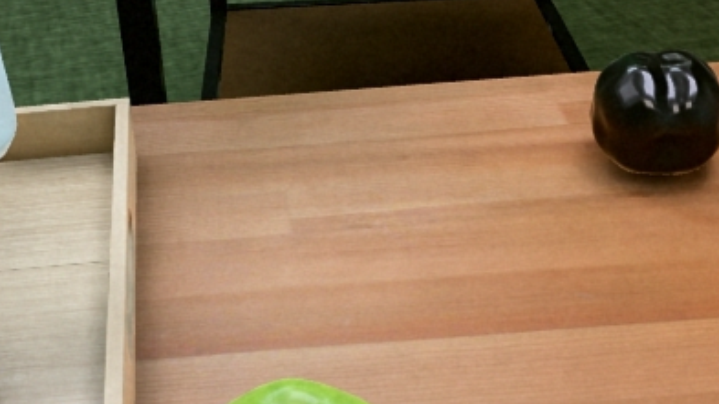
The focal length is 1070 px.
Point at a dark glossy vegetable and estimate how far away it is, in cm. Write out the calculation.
Location: (690, 110)
Edge pixels: (658, 51), (658, 173)
Span in the image = 173 - 51 = 122 px
True span ~ 6.3 cm
Depth = focal length * true span / span in the image = 1070 * 6.3 / 122 = 55.3 cm
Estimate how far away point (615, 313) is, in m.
0.473
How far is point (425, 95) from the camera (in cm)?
65.3
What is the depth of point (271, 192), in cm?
57.3
